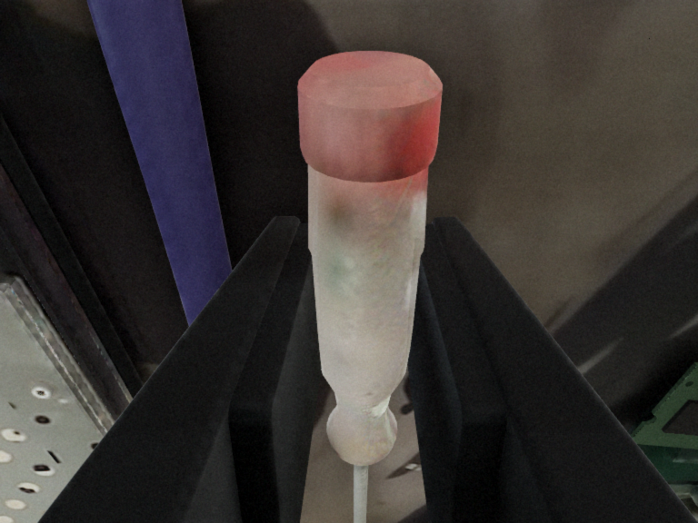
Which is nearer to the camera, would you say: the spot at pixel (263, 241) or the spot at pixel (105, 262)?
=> the spot at pixel (263, 241)
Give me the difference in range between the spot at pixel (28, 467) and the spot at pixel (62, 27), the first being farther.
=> about 4.1 cm
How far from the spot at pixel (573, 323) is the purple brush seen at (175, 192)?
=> about 9.0 cm
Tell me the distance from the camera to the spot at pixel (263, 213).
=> about 9.0 cm
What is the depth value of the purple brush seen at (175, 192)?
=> about 7.6 cm
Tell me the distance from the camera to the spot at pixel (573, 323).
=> about 10.9 cm
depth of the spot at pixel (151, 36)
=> about 6.4 cm
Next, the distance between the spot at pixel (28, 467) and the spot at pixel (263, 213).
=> about 8.5 cm
